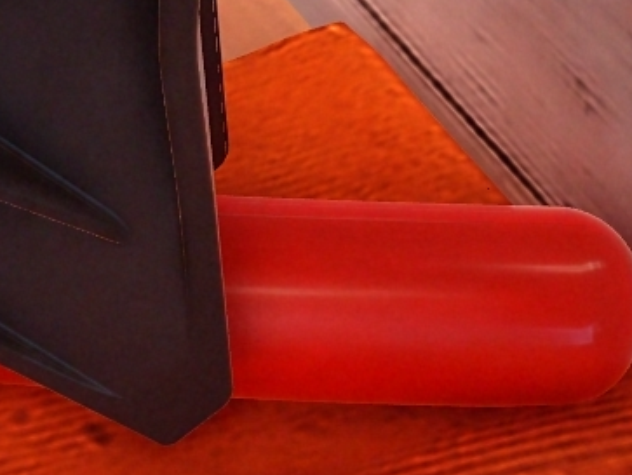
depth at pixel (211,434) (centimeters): 30
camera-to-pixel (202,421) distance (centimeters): 29
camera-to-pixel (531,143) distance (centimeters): 33
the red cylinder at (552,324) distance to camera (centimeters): 30
